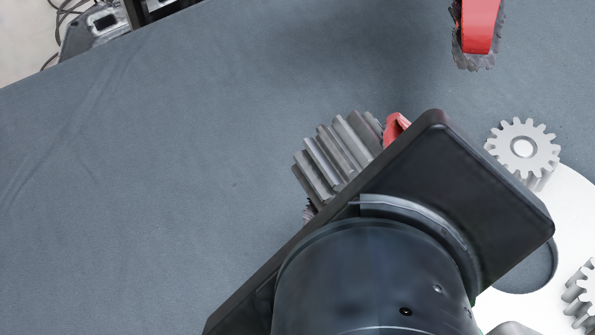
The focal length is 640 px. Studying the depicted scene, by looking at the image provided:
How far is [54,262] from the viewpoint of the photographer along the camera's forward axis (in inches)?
15.35

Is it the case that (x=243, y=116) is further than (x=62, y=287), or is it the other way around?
(x=243, y=116)

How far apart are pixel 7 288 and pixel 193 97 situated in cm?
16.8

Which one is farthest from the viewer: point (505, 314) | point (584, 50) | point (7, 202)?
point (584, 50)

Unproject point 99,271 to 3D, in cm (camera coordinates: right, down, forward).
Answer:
(-11.9, 6.2, 38.5)

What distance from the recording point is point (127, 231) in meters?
0.397

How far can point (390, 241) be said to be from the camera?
0.172 meters

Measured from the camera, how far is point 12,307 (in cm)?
37.7

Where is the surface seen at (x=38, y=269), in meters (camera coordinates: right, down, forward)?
(-0.156, 0.061, 0.388)

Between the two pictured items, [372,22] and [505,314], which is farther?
[372,22]

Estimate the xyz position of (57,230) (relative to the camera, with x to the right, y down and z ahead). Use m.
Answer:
(-0.149, 0.039, 0.400)

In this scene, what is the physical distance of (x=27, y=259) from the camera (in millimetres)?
392

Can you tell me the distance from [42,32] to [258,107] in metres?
1.431

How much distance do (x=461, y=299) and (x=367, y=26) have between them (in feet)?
1.087

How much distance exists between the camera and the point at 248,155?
1.374 ft

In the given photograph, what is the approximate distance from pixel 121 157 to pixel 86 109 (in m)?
0.050

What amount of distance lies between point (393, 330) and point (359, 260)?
0.029 meters

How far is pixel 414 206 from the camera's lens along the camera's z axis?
0.598 feet

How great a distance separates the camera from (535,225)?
18.4 centimetres

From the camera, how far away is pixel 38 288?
1.254ft

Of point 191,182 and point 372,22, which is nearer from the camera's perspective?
point 191,182

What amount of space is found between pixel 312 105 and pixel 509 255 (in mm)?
261

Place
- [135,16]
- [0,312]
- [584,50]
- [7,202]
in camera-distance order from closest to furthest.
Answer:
[0,312] < [7,202] < [584,50] < [135,16]
